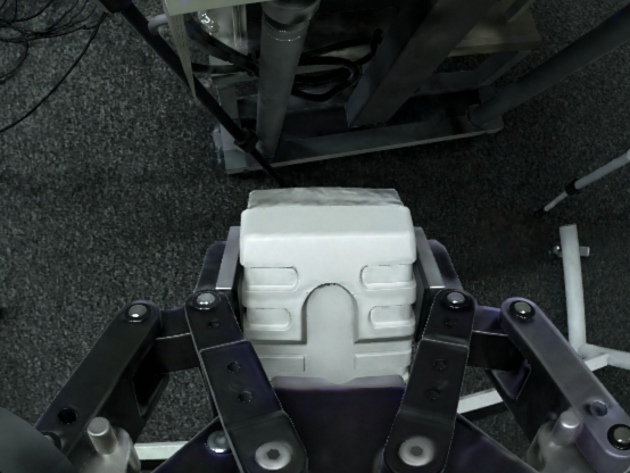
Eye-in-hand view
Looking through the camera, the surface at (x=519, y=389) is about 13.0 centimeters away.
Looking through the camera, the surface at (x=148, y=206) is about 96.5 centimeters away.
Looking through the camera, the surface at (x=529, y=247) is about 104.8 centimeters away.
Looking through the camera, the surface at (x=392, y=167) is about 102.2 centimeters away.
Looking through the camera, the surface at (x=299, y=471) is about 8.2 centimeters away.
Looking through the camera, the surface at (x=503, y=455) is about 9.3 centimeters away.
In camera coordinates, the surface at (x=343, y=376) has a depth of 15.8 centimeters.
